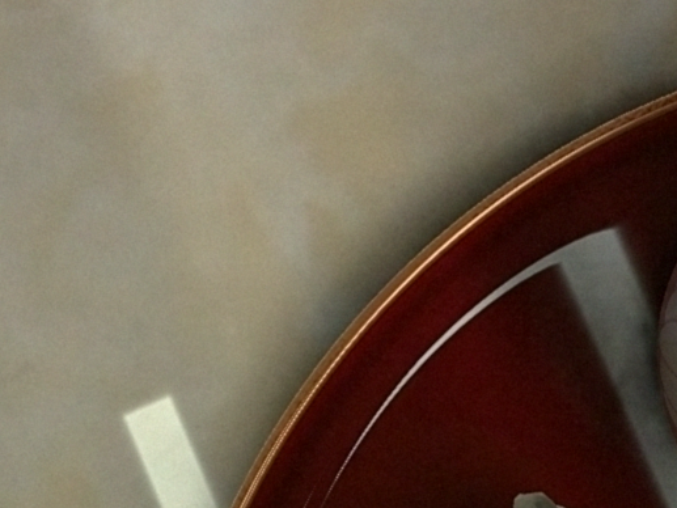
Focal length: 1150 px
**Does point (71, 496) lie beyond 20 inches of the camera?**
No.

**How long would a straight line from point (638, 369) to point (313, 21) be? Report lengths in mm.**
Approx. 98 millimetres.

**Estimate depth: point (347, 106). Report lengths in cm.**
Approx. 23.8 centimetres.

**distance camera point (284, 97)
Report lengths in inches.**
Approx. 9.3 inches.

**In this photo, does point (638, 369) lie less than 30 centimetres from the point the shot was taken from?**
Yes.

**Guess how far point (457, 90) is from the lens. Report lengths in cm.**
Approx. 23.8 centimetres.

